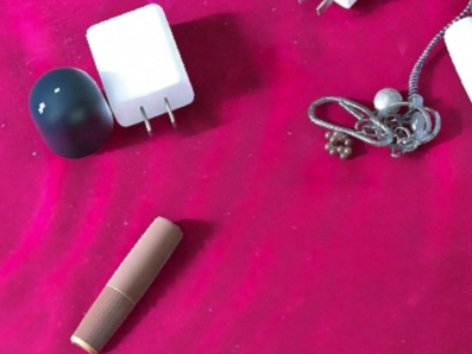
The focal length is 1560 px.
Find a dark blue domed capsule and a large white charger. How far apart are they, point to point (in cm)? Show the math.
Dark blue domed capsule: pixel (70, 99), depth ≈ 75.1 cm
Large white charger: pixel (143, 36), depth ≈ 78.0 cm
Offset across the image ≈ 4.6 cm
Depth offset = 78.0 - 75.1 = 2.9 cm
Distance = √(offset across the image² + depth offset²) = √(4.6² + 2.9²) = 5.4 cm
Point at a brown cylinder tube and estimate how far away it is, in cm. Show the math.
Location: (118, 294)
Opposite edges: (109, 311), (172, 223)
Size in the image = √((172 - 109)² + (311 - 223)²) = 108 px
Actual size ≈ 5.2 cm
Depth = focal length · actual size / size in the image = 1560 · 5.2 / 108 = 75.1 cm
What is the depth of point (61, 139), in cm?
76.4
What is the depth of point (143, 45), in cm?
77.7
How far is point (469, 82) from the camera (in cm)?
75.1
